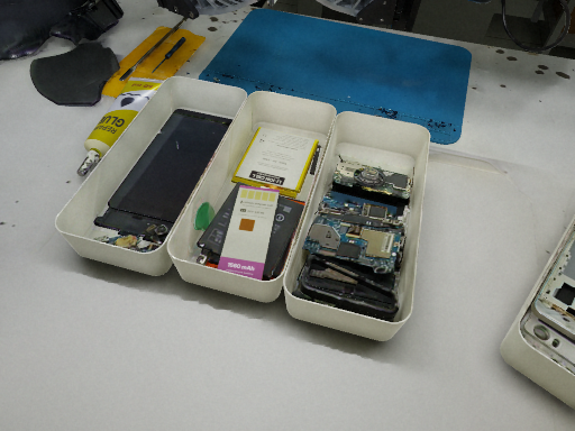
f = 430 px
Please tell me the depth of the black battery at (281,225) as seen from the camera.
around 35.6 cm

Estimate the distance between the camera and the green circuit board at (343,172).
around 38.9 cm

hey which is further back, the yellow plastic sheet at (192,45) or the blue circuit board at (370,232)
the yellow plastic sheet

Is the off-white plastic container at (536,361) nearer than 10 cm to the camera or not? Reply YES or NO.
NO

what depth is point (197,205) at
around 34.9 cm

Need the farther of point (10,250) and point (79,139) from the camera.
point (79,139)

